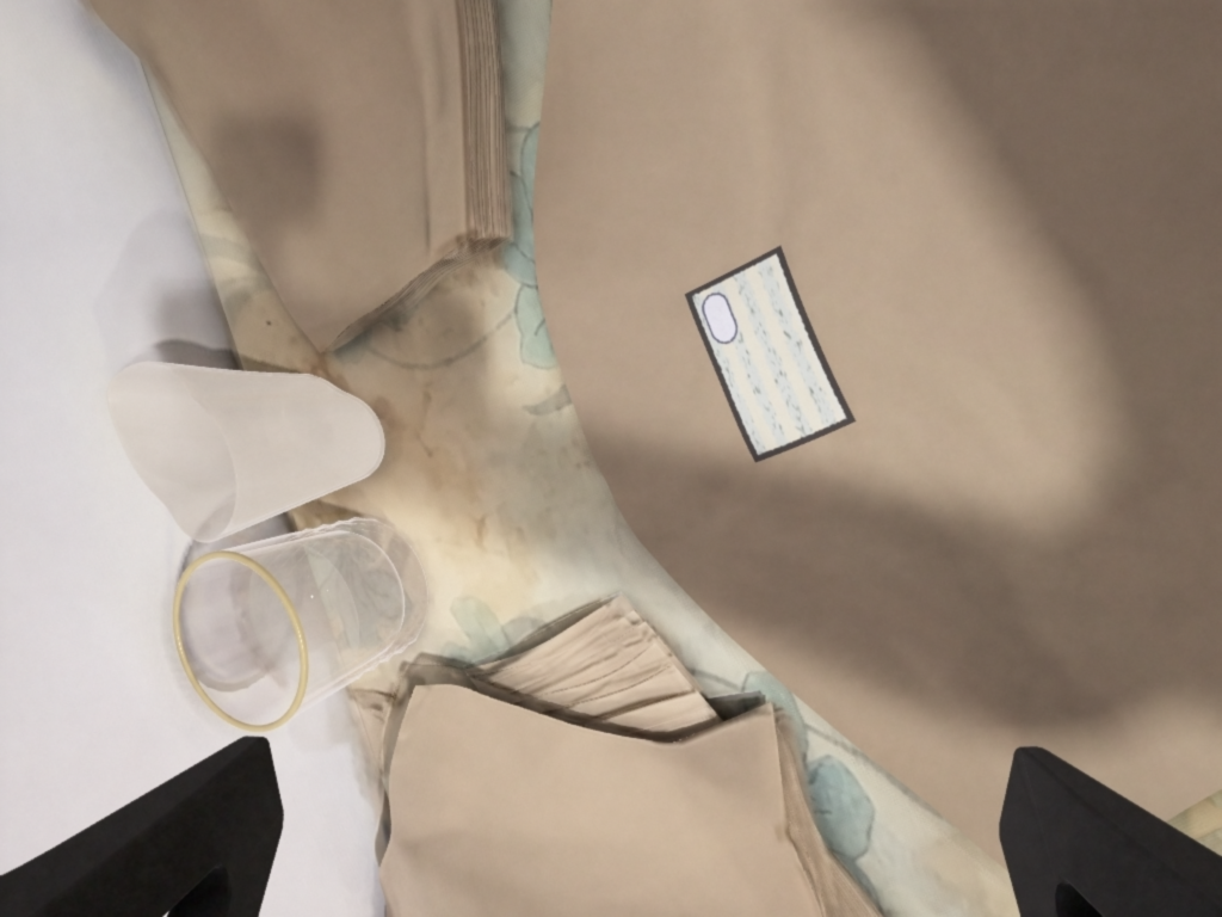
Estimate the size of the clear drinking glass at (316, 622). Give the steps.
Actual span ≈ 12.6 cm
Endpoints: (179, 656), (428, 595)
Span in the image = √((428 − 179)² + (656 − 595)²) = 256 px
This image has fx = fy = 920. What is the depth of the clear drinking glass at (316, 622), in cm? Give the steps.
Depth = focal length × actual span / span in the image = 920 × 12.6 / 256 = 45.3 cm
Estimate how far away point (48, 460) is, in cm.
44.2
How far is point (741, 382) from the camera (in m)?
0.401
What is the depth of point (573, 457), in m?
0.452
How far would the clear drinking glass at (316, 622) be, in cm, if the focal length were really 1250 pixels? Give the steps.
Depth = focal length × actual span / span in the image = 1250 × 12.6 / 256 = 61.5 cm
